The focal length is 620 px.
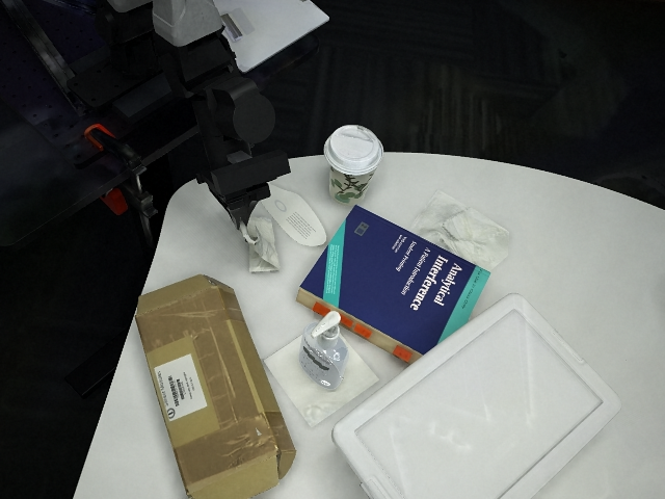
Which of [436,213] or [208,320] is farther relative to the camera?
[436,213]

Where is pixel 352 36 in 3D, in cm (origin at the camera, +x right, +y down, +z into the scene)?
(7.8, -81.3, 235.3)

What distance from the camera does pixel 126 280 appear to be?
5.643 ft

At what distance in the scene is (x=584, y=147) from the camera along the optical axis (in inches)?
86.13

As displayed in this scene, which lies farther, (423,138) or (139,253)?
(423,138)

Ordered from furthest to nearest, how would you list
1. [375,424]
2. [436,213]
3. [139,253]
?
[139,253], [436,213], [375,424]

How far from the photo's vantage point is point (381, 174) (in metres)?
1.093

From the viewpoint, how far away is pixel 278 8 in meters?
1.066

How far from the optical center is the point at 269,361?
885 mm

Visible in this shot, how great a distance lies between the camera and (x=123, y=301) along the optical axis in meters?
1.685

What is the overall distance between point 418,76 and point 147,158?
159.6cm

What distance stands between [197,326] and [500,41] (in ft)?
6.678

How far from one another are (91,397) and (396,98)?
4.608 ft

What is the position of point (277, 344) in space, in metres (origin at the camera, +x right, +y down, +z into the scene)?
(-0.080, 0.140, 0.904)

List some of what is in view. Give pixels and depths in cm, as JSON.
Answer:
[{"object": "pale paper", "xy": [352, 379], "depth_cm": 88.7}, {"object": "white napkin", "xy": [264, 259], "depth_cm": 93.2}, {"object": "blue book", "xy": [395, 286], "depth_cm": 92.6}, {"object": "brown cardboard box", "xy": [194, 352], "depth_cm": 82.4}]

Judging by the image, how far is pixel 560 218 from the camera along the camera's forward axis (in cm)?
108.6

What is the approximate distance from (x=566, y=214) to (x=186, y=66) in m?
0.712

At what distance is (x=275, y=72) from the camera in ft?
3.265
